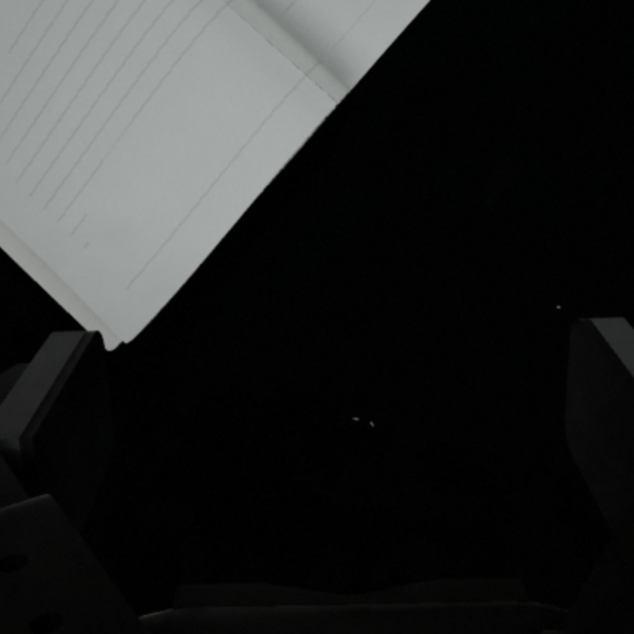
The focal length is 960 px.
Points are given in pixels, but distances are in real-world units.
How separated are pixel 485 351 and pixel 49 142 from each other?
0.652ft

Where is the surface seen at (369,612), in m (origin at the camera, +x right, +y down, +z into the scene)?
(0.004, 0.025, 0.082)

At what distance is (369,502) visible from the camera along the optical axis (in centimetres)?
42.4

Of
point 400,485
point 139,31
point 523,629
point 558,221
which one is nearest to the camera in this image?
point 523,629

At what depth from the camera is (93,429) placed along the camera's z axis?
0.461 ft

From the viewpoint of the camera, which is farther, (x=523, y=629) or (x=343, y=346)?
(x=343, y=346)

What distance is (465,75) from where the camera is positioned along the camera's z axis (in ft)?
1.267

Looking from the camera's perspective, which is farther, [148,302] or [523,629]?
[148,302]

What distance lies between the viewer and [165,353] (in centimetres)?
41.5

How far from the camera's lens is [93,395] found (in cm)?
14.1

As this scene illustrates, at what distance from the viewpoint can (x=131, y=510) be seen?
16.92 inches

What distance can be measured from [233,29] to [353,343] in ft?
0.452

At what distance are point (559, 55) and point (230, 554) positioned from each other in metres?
0.255

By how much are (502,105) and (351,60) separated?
0.209 feet

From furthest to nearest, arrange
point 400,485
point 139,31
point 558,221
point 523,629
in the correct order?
point 400,485 > point 558,221 > point 139,31 > point 523,629

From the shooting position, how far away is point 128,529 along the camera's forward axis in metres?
0.432

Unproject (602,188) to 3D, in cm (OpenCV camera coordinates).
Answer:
(11.6, -5.3, 39.3)

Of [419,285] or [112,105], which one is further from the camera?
[419,285]

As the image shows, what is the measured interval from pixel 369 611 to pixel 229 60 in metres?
0.307

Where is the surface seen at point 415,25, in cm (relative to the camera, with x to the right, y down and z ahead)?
(4.0, -11.7, 38.3)

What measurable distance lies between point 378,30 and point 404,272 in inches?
3.89

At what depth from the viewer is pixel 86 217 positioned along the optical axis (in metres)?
0.385

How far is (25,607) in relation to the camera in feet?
0.243
